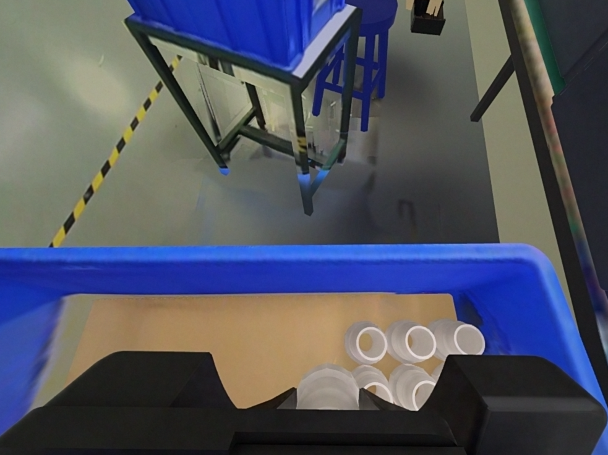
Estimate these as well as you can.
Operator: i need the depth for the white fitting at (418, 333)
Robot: Around 22.3 centimeters
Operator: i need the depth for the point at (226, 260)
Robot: Around 18.6 centimeters
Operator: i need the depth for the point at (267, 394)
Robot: Around 24.4 centimeters
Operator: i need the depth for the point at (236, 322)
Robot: Around 28.0 centimeters
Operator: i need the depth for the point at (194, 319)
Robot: Around 28.8 centimeters
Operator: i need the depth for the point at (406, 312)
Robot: Around 26.1 centimeters
